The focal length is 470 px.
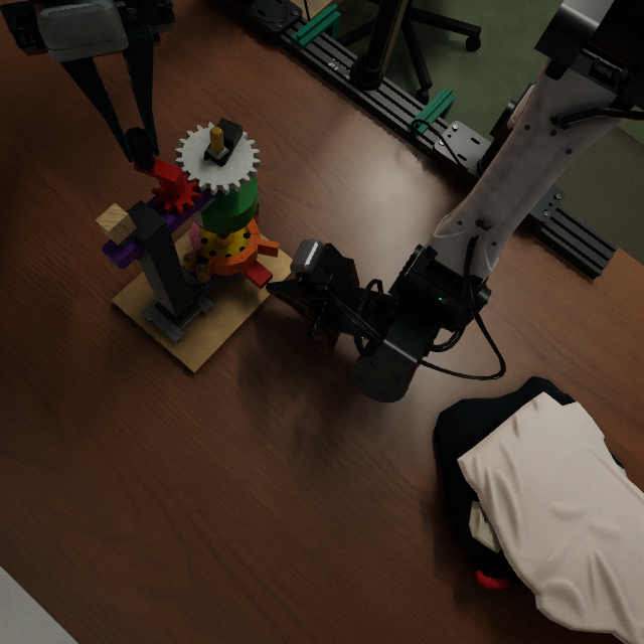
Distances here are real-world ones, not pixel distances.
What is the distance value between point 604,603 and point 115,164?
0.787 metres

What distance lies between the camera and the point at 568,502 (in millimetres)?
496

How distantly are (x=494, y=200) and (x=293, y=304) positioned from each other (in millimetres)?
280

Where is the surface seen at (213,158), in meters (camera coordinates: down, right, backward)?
(-0.146, -0.096, -0.420)

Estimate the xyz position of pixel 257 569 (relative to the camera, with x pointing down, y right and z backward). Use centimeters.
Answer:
(27.4, -7.2, -52.3)

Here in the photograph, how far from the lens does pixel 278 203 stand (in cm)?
67.1

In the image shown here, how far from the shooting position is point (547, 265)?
69.9cm

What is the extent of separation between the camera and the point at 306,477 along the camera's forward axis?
1.837ft

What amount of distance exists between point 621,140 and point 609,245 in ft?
1.965

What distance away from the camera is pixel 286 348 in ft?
1.988

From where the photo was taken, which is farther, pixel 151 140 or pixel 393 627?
pixel 393 627

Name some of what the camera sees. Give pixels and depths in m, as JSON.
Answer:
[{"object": "wooden block peg", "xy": [118, 232], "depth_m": 0.361}, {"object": "black post", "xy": [167, 292], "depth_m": 0.487}, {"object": "gear", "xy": [201, 173], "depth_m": 0.412}, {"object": "white clothes", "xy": [549, 466], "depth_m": 0.503}, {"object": "crank", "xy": [170, 177], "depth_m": 0.376}]

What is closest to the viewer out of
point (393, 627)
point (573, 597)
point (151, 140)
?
point (151, 140)

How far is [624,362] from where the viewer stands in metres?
0.665

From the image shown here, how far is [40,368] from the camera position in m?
0.558

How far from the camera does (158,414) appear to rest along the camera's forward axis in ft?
1.837

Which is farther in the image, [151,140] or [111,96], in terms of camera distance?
[111,96]

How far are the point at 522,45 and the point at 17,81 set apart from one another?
1.900 m
